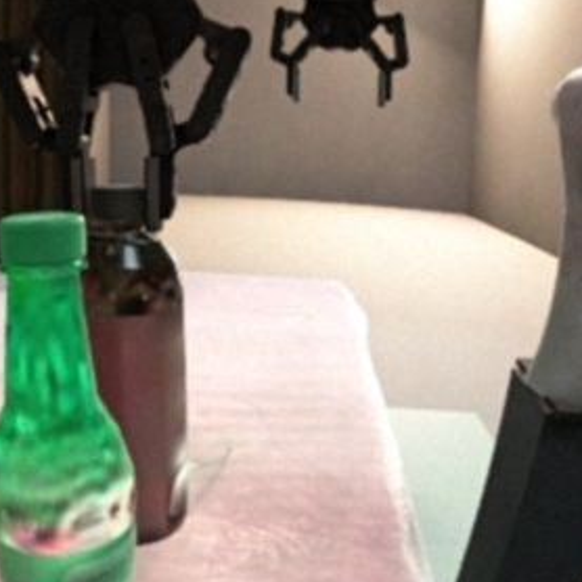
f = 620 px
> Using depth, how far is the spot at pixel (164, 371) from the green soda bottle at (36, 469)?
Roughly 4.1 inches.
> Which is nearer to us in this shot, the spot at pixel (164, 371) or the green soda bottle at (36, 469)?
The green soda bottle at (36, 469) is nearer the lens.
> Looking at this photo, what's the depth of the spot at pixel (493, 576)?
About 28.2 inches.
